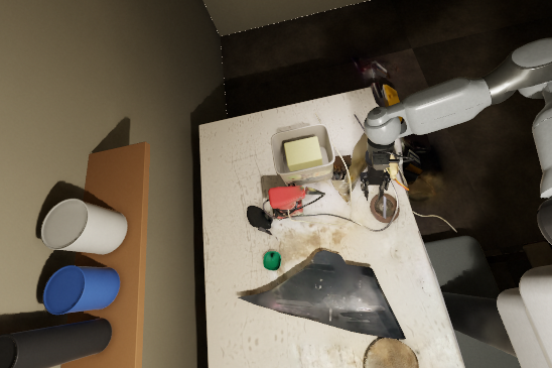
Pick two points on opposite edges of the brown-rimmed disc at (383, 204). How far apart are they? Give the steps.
Real size ~ 10.2 cm
Endpoints: (378, 220), (387, 193)
Apparent size = sqrt((387 - 378)**2 + (220 - 193)**2) = 28 px
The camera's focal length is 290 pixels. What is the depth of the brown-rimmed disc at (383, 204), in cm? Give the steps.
Depth = focal length * real size / apparent size = 290 * 10.2 / 28 = 105.6 cm
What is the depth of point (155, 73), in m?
1.229
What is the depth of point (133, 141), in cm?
97.3
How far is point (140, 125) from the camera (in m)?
1.034
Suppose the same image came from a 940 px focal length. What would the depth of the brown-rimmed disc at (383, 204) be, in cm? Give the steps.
Depth = focal length * real size / apparent size = 940 * 10.2 / 28 = 342.4 cm
